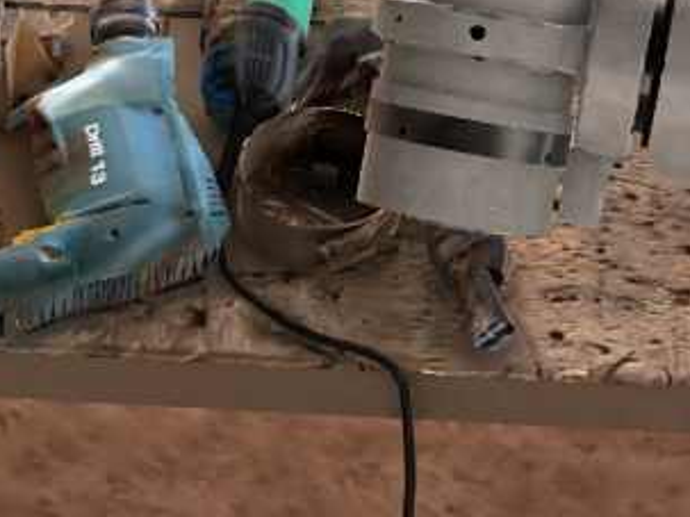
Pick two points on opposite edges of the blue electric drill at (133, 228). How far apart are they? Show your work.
Actual size ≈ 13.2 cm
Edges: (34, 165), (202, 273)
Size in pixels = √((202 - 34)² + (273 - 165)²) = 200 px
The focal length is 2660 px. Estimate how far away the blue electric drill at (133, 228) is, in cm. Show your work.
Distance from the camera = focal length × actual size / size in pixels = 2660 × 13.2 / 200 = 175.6 cm
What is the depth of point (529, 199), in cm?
111.3
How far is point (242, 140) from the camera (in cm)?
175.7
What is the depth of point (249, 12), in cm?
179.2
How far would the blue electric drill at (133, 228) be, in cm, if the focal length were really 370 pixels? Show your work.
Distance from the camera = focal length × actual size / size in pixels = 370 × 13.2 / 200 = 24.4 cm
